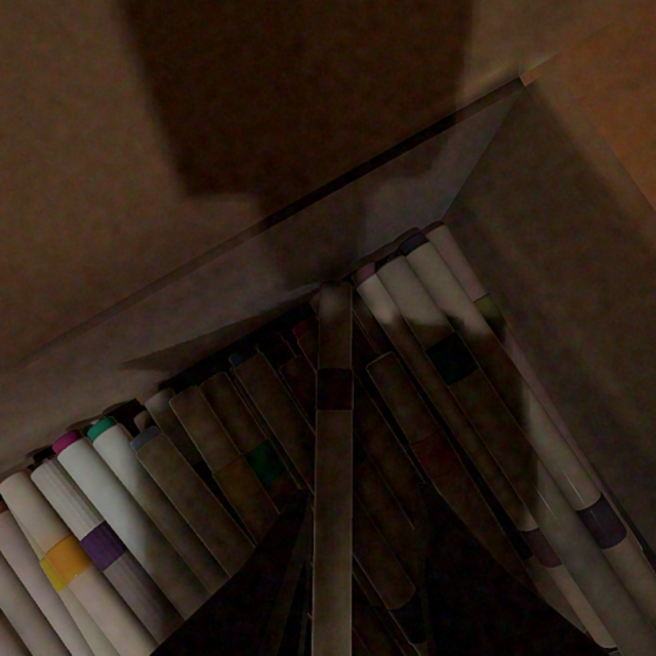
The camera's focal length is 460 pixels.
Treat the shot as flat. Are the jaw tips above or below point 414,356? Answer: below
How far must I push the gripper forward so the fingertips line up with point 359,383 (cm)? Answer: roughly 4.3 cm
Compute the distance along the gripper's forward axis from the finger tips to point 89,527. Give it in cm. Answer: roughly 1.9 cm
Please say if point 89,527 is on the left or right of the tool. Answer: left
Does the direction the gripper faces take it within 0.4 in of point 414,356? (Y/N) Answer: N
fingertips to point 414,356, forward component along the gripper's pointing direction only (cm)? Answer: roughly 3.8 cm
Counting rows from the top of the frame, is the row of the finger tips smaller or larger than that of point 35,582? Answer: smaller
